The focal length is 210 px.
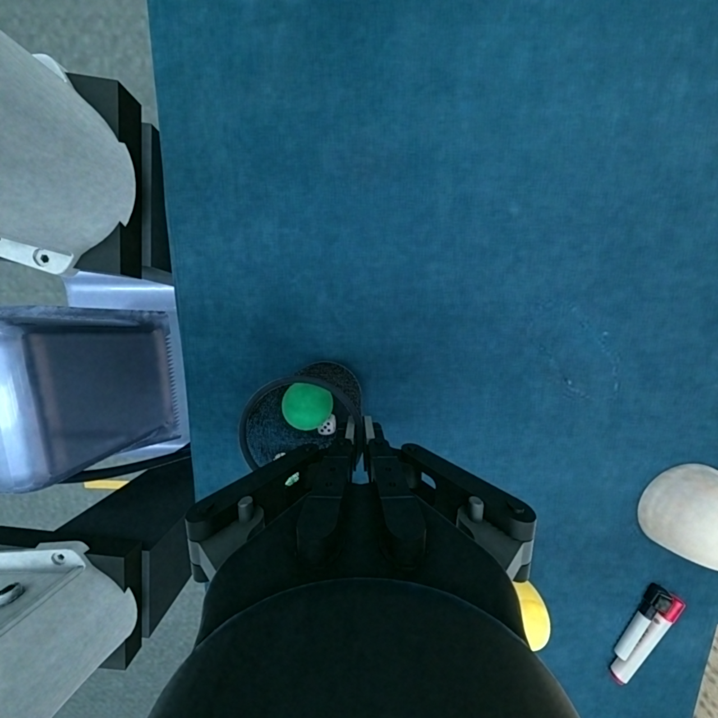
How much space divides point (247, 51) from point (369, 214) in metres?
0.19

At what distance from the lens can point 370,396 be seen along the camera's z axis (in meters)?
0.25

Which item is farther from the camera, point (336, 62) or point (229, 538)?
point (336, 62)

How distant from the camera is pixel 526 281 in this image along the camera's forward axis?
23.3 centimetres

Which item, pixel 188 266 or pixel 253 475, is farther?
pixel 188 266

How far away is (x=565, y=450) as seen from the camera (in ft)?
0.85

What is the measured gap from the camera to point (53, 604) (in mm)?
221

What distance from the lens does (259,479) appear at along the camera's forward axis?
9.1 cm

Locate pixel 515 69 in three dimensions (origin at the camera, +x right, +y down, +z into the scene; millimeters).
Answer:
(154, -286, 208)

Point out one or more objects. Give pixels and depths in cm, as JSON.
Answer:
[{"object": "black mesh cup", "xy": [350, 404], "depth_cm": 14.3}, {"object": "white marker", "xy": [622, 673], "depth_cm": 28.9}]

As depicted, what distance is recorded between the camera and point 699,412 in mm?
254

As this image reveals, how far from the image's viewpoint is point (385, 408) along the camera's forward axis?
25.1 cm

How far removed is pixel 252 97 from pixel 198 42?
67 millimetres

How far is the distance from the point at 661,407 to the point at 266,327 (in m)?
0.48

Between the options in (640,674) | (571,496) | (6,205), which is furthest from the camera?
(640,674)

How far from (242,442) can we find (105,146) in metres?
0.29

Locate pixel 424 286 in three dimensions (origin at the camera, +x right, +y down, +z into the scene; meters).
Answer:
(0.073, -0.081, 0.233)

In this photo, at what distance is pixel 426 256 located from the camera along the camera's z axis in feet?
0.75
